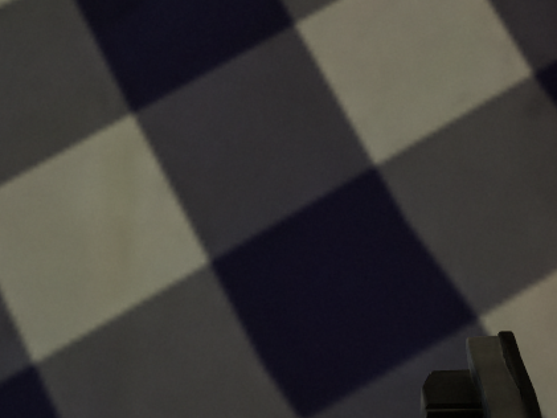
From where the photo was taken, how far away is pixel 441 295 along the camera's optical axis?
0.259m

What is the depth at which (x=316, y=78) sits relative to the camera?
0.271 m

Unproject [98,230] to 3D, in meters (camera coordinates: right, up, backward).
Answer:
(-0.040, -0.005, -0.267)

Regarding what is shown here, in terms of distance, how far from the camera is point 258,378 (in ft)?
0.845

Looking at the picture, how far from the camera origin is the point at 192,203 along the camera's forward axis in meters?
0.267

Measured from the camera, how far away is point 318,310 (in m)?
0.260

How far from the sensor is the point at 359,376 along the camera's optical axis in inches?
10.09

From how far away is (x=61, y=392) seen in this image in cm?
25.9

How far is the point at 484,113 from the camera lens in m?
0.267

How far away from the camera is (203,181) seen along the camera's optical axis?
0.878 ft

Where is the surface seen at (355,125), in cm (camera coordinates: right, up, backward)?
(1.8, 1.9, -26.8)
